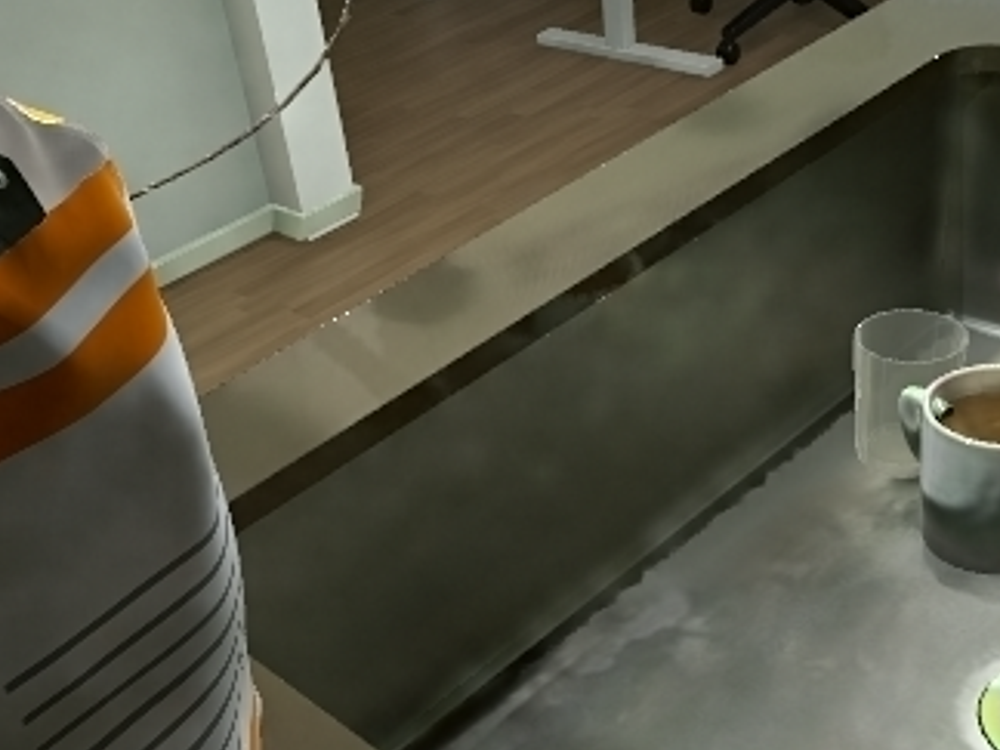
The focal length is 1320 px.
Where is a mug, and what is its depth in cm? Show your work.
Location: (976, 458)
Endpoints: (990, 364), (990, 574)
Size in the image = 574 - 364 = 210 px
Actual size ≈ 13.1 cm
Distance from the camera = focal length · actual size / size in the image = 1320 · 13.1 / 210 = 82.3 cm
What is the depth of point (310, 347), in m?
0.748
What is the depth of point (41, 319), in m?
0.266
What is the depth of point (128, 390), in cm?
29.5
